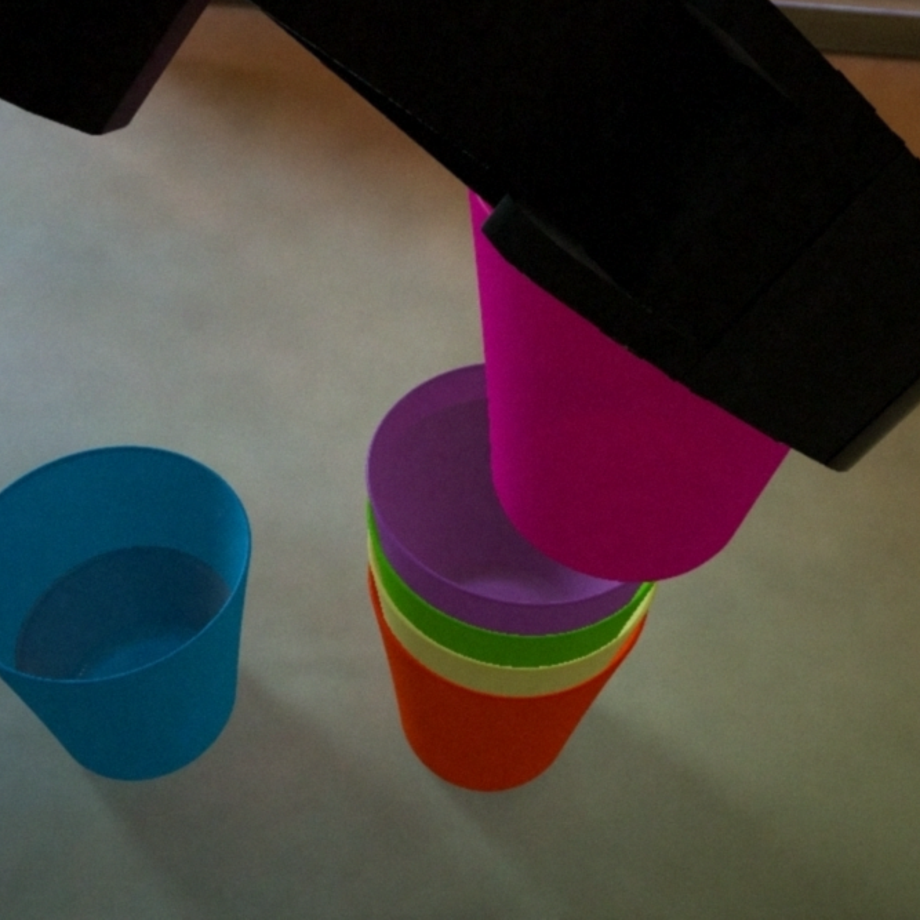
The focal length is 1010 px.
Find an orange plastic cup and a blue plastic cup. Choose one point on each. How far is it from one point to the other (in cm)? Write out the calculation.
Orange plastic cup: pixel (488, 730), depth: about 27.4 cm
Blue plastic cup: pixel (127, 564), depth: about 32.3 cm
Difference in the image plane: about 12.0 cm
Depth difference = 32.3 - 27.4 = 4.9 cm
Straight-line distance = sqrt(difference in the image plane^2 + depth difference^2) = sqrt(12.0^2 + 4.9^2) = 13.0 cm
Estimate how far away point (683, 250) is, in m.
0.081
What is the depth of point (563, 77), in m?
0.075
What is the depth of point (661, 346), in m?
0.086
